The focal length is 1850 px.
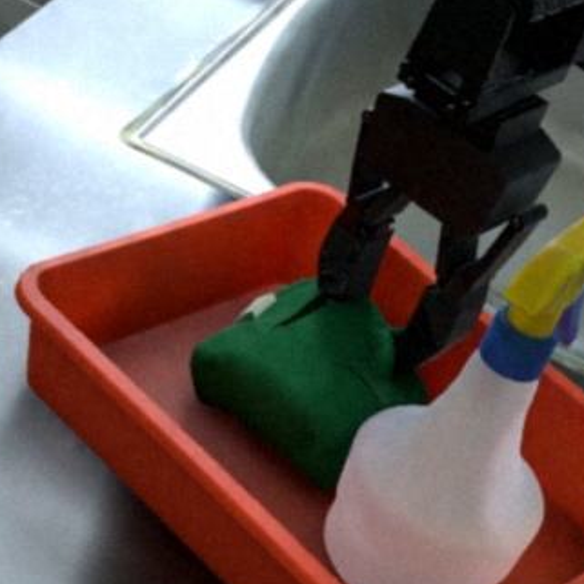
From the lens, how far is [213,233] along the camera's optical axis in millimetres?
1005

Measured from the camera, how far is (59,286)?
3.038 feet

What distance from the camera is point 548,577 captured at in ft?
3.114

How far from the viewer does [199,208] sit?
3.660 ft

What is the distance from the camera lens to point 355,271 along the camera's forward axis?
0.972 metres

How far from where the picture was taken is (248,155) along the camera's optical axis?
1185mm

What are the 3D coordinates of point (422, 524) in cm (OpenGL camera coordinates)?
(6.0, -10.6, -85.0)

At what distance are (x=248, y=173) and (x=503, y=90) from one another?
0.321 m

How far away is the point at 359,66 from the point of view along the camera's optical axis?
1.577 m

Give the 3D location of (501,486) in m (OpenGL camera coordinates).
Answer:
(0.096, -0.090, -0.863)

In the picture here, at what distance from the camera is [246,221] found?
40.27 inches

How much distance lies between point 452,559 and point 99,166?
1.241ft

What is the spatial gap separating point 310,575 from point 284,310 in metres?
0.200
